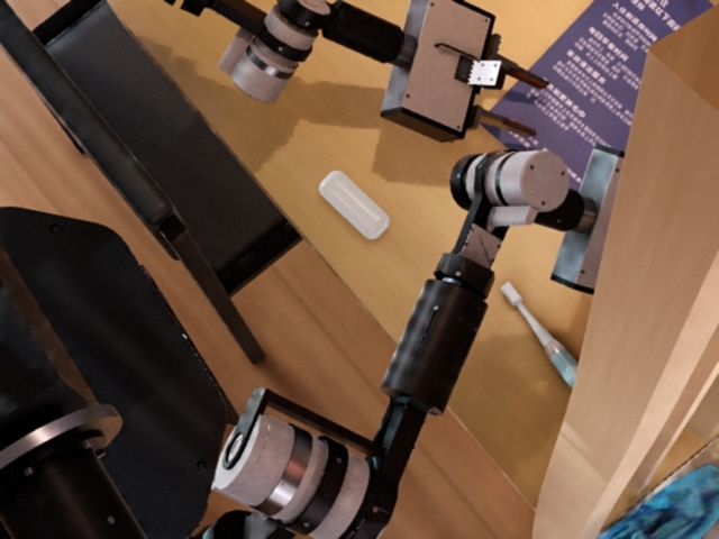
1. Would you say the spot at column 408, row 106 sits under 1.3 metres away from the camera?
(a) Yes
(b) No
b
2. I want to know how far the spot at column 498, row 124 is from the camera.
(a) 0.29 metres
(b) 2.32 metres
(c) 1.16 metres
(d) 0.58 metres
b
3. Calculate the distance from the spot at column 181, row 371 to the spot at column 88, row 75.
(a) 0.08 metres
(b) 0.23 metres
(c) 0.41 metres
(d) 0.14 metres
c
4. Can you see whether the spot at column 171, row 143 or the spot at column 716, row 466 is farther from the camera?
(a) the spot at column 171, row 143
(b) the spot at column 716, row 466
a
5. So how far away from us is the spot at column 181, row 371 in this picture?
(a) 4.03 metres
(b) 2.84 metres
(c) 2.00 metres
b
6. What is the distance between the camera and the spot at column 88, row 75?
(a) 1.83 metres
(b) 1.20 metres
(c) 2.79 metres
c
